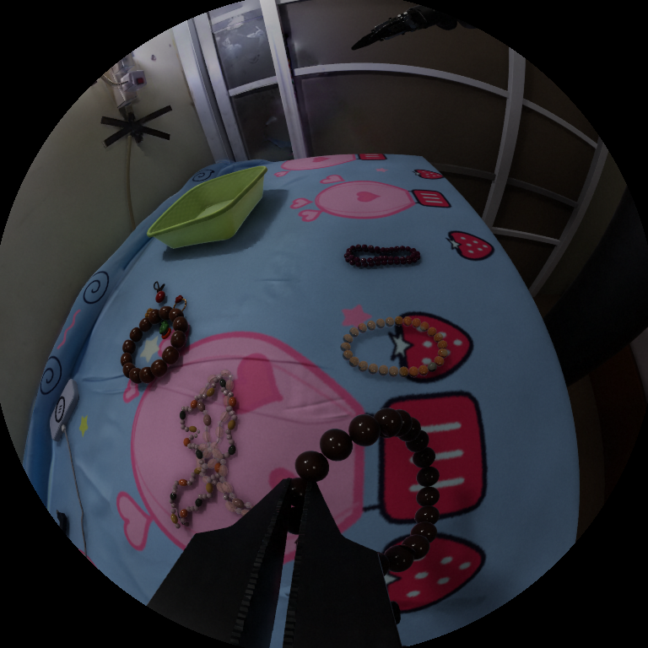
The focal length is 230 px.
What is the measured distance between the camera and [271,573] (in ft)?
0.074

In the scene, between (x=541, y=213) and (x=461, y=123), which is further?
(x=541, y=213)

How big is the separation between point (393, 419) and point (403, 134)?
76.2cm

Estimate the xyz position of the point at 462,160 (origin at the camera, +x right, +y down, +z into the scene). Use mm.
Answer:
(453, -533, 519)

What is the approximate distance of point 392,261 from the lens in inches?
8.74

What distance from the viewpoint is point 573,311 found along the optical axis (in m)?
0.172

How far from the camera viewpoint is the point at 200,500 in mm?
117

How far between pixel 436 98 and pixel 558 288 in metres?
1.350

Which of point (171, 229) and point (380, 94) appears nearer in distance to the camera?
point (171, 229)

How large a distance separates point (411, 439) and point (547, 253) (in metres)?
1.336

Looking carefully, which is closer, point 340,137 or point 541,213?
point 340,137

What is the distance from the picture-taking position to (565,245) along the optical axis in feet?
2.038

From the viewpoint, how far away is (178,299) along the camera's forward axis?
23.6 centimetres

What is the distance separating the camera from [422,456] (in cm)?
7.6

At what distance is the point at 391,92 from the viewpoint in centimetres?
38.1

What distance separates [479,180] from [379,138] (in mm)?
385

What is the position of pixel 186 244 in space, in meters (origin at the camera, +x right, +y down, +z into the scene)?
(-0.218, -0.127, 0.306)
